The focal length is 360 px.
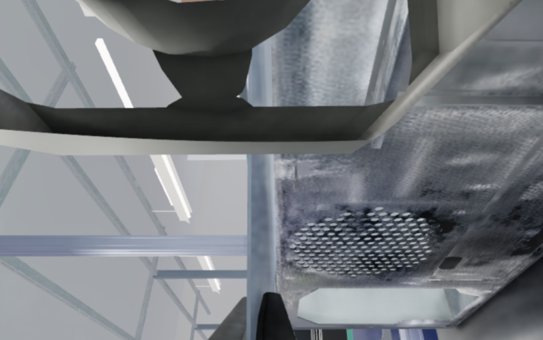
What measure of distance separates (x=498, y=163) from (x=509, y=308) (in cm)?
15.8

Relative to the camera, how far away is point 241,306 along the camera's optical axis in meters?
0.097

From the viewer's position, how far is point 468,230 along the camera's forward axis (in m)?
0.196

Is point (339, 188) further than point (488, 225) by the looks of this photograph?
No

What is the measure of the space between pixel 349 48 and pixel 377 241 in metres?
0.127

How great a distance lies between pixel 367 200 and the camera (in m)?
0.171

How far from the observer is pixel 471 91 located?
4.87 inches

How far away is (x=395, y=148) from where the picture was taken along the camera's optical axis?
0.141 meters

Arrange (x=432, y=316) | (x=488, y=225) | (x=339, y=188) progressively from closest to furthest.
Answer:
1. (x=339, y=188)
2. (x=488, y=225)
3. (x=432, y=316)

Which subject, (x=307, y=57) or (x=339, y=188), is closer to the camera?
(x=307, y=57)

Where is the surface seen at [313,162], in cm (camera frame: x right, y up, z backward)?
(1.7, 0.3, -14.9)

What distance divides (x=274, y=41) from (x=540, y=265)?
0.219m

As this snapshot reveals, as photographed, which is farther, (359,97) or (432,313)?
(432,313)

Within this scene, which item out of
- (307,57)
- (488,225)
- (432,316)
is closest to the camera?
(307,57)

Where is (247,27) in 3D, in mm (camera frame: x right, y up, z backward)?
(-1, 8, -19)

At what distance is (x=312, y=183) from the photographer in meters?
0.161

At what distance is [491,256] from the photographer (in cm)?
22.0

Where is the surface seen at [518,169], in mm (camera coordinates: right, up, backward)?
(107, 0, -154)

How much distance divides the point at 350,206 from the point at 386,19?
0.309 ft

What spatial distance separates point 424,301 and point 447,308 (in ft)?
0.066

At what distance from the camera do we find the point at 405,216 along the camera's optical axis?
182mm

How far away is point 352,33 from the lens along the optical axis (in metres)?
0.103
